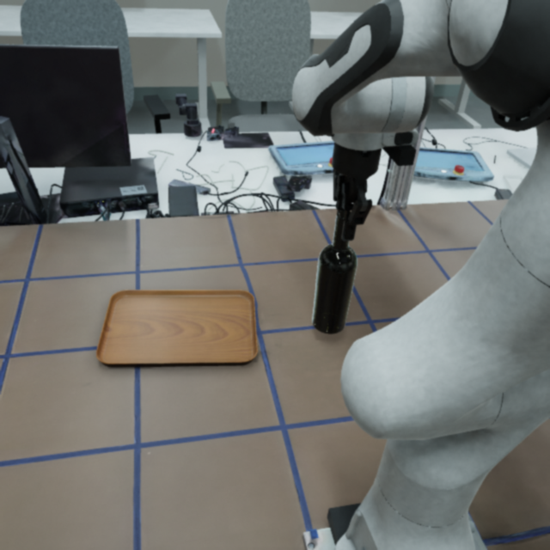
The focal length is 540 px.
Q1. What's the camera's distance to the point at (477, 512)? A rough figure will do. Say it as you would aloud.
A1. eighty-one centimetres

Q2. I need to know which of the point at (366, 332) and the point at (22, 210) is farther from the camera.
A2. the point at (22, 210)

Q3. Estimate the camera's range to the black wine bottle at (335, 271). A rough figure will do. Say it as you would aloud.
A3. ninety-six centimetres

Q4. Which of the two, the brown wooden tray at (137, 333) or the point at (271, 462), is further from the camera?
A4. the brown wooden tray at (137, 333)

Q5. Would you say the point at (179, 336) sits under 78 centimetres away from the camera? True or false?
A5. false

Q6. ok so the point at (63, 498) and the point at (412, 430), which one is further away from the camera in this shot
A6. the point at (63, 498)

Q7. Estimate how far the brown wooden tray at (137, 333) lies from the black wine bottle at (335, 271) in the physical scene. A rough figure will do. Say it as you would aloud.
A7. forty-two centimetres

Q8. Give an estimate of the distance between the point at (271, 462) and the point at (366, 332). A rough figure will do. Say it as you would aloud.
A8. thirty-seven centimetres

